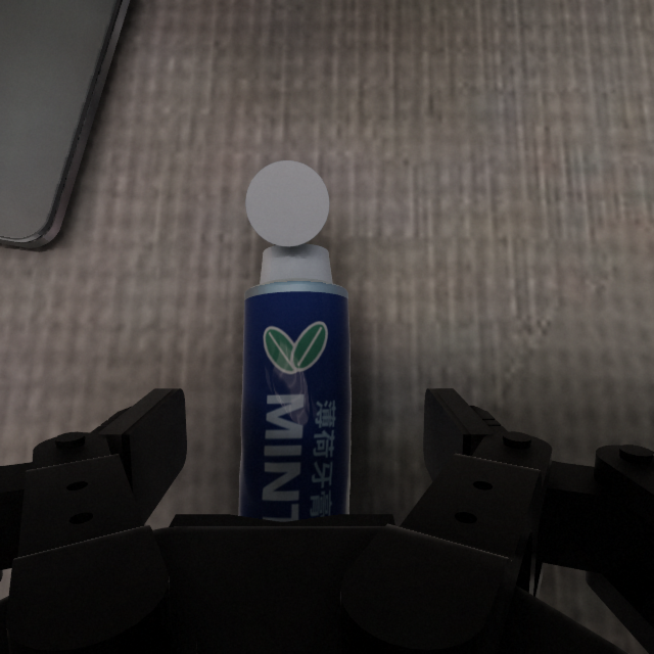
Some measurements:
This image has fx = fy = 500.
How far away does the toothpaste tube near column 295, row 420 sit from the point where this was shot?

15.2 cm

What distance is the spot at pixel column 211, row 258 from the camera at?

20.2 cm

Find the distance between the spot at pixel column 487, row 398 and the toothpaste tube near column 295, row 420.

8.1 cm

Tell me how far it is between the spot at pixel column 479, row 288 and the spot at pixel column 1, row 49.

21.8 cm

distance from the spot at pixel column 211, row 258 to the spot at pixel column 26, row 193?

7.3 cm

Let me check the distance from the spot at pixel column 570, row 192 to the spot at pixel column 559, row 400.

8.7 cm

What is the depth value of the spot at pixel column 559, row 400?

19.1 cm

